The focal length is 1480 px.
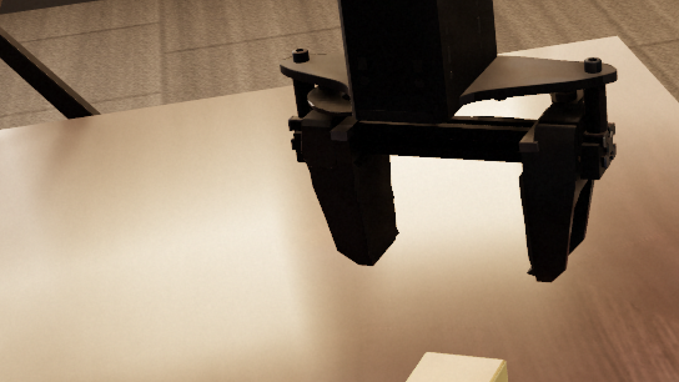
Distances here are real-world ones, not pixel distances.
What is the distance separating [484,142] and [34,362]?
0.394 metres

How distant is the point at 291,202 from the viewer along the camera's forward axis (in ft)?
2.935

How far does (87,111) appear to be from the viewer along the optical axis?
107.1 centimetres

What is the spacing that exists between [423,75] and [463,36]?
0.020 meters

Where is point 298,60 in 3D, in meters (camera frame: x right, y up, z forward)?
(-0.012, 0.039, 0.445)

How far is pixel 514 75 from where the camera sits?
413mm

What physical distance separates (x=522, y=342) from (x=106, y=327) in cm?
22.0

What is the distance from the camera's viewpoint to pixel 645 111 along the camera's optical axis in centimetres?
95.5

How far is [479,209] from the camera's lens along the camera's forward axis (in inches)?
33.64

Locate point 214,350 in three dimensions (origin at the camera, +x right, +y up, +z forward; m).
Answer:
(-0.063, -0.080, 0.746)

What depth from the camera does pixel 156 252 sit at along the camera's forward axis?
0.856m

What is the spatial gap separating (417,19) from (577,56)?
696 millimetres

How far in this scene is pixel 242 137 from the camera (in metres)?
0.998

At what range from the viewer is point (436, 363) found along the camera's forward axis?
493 mm

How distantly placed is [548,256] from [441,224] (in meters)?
0.414

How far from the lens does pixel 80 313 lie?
2.623ft

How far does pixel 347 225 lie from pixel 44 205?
0.517 meters

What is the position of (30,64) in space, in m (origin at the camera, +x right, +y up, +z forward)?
(-0.213, 0.087, 1.052)
